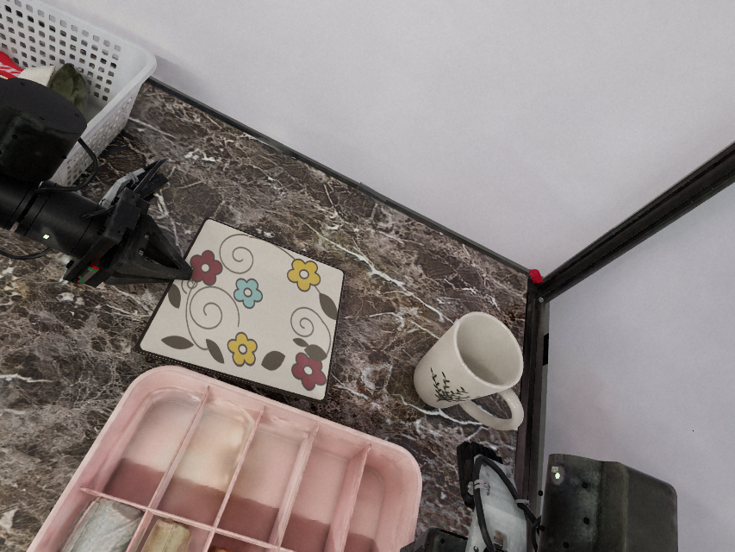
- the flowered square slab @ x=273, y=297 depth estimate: 54 centimeters.
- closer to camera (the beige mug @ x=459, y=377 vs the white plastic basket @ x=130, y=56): The beige mug.
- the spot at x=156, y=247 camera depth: 48 centimeters.
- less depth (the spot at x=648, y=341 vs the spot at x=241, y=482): The spot at x=241, y=482.
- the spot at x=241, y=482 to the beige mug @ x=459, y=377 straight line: 27 centimeters.
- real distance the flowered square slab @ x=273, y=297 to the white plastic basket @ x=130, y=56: 39 centimeters.
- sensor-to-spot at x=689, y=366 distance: 49 centimeters.
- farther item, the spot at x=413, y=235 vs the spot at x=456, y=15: The spot at x=413, y=235.
